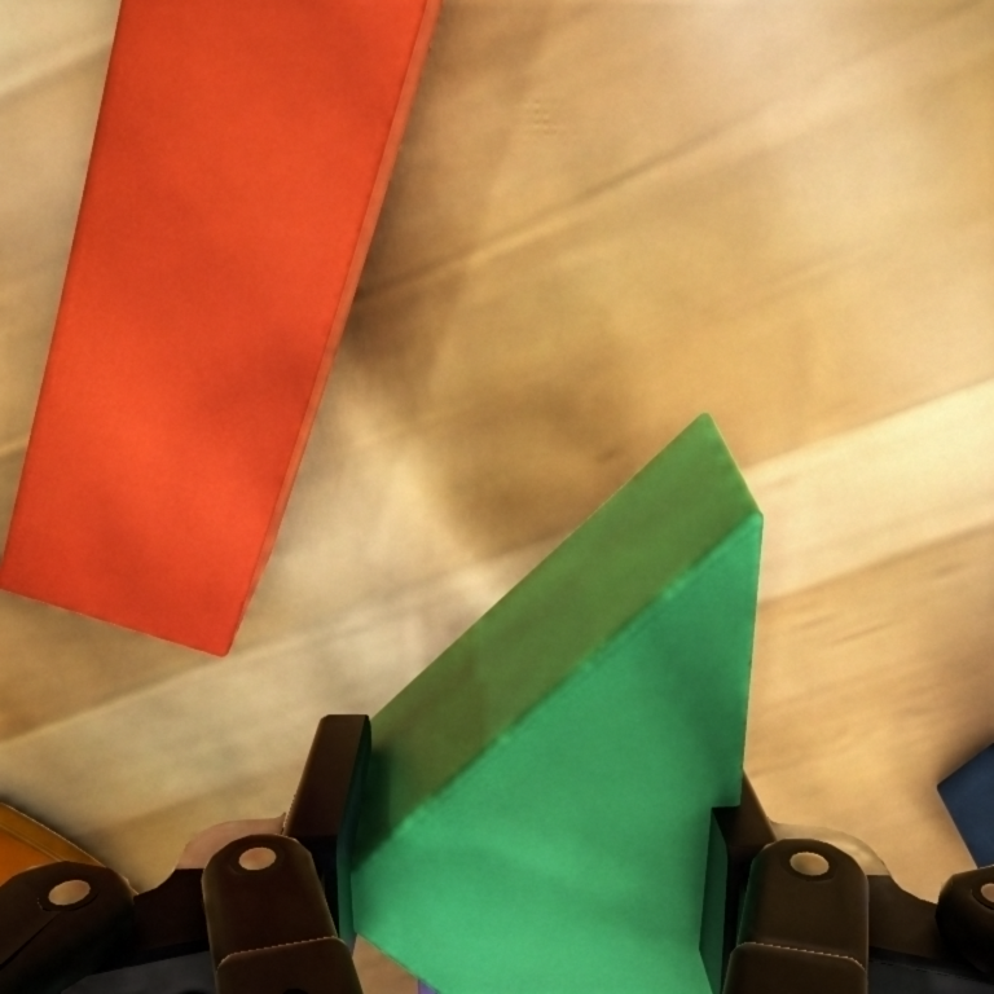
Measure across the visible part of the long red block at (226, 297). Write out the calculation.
True size ≈ 3.8 cm
Opposite edges: (71, 252), (342, 332)
Size in pixels = sqrt((342 - 71)^2 + (332 - 252)^2) = 283 px
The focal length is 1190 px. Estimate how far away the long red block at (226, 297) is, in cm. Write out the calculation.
Depth = focal length * true size / size in pixels = 1190 * 3.8 / 283 = 16.0 cm
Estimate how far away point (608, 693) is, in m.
0.138
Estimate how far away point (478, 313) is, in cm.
20.2
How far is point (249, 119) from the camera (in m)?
0.154
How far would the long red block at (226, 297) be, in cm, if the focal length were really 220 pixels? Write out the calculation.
Depth = focal length * true size / size in pixels = 220 * 3.8 / 283 = 3.0 cm
